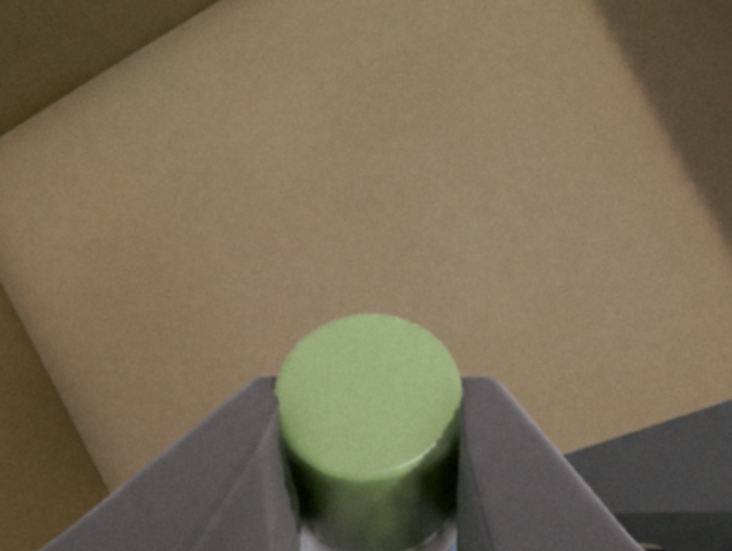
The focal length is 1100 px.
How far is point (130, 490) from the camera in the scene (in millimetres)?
61

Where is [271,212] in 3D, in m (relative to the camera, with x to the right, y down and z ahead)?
(-0.031, -0.020, 0.361)

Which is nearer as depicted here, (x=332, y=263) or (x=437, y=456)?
(x=437, y=456)

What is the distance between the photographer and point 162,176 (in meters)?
0.369

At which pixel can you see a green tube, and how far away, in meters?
(359,459), 0.076 meters

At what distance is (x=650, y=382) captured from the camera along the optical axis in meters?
0.336

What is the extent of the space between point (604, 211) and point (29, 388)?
0.192 m

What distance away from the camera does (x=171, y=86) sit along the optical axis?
0.369 meters

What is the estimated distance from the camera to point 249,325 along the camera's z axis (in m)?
0.362

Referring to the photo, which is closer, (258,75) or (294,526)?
(294,526)

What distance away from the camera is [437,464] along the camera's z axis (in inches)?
3.07

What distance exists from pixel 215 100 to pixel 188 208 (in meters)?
0.036

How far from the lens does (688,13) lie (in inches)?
13.25

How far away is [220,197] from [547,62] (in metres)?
0.114

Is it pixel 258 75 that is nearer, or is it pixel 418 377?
pixel 418 377

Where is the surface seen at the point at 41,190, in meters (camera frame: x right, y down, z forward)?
(-0.108, -0.028, 0.377)

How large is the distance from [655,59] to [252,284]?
14.6cm

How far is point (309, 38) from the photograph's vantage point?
36.0 centimetres
